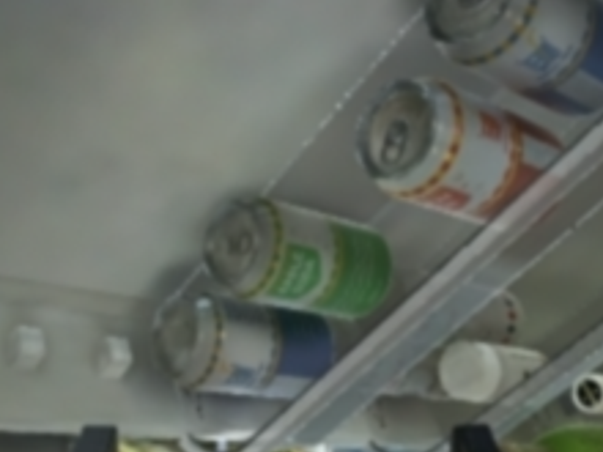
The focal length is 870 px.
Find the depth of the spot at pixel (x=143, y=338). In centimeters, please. Roughly 60.9 cm.
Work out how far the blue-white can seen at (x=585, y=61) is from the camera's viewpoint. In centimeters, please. 45.1 cm or so.
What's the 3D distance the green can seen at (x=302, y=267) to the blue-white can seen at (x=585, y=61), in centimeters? It's about 20.1 cm.
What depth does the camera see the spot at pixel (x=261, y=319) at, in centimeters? Depth: 57.6 cm.
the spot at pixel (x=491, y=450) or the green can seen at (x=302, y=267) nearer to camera Going with the spot at pixel (x=491, y=450).
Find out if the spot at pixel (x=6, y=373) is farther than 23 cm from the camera Yes.
